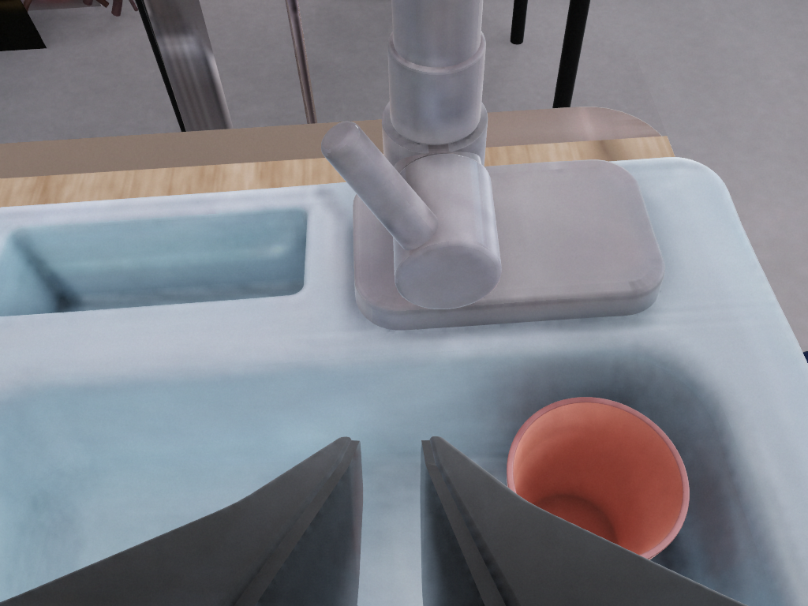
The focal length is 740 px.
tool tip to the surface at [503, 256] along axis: 0.109 metres
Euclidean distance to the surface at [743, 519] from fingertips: 0.124 metres
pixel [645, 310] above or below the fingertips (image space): above
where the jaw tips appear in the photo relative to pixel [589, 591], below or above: above
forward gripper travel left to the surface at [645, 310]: 0.099 metres
